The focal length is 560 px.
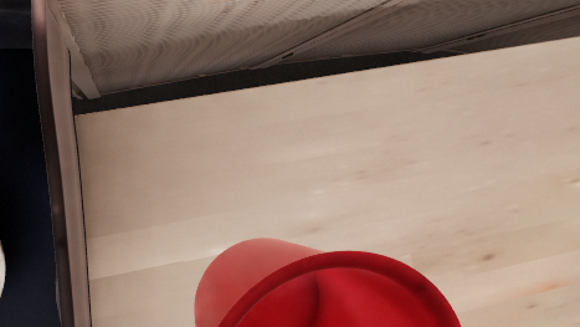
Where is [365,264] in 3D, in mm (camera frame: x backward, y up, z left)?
(-145, -26, -19)

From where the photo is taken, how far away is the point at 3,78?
15.17 inches

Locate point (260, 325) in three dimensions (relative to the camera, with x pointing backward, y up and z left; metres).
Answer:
(-0.220, -0.064, 0.012)

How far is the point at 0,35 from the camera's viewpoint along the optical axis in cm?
33.6

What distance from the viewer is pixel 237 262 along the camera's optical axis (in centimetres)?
18.1

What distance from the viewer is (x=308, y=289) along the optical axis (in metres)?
0.225

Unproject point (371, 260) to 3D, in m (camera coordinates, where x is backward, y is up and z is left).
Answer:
(-0.144, -0.025, -0.021)

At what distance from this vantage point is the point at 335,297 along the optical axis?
21.3 cm

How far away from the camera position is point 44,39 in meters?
0.226

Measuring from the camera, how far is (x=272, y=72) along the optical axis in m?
1.264

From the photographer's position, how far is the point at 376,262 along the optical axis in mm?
145

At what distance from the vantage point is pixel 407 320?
0.169m
